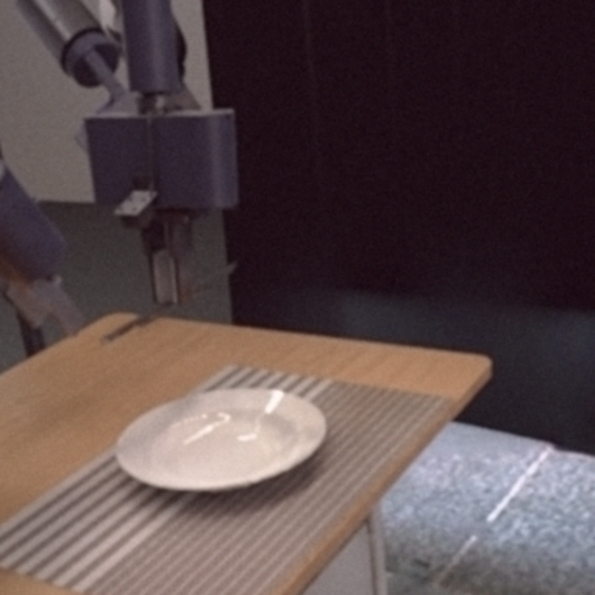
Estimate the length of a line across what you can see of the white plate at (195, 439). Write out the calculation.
True size ≈ 20.8 cm
Edge pixels: (118, 439), (321, 439)
Apparent size = 321 - 118 = 203 px
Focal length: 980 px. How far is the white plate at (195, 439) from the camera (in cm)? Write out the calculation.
Depth = focal length * true size / apparent size = 980 * 20.8 / 203 = 100.4 cm
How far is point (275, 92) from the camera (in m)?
2.296
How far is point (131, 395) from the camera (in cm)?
118.7
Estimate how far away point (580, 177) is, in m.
1.950
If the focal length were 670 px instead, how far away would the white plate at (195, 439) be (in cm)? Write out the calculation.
Depth = focal length * true size / apparent size = 670 * 20.8 / 203 = 68.7 cm
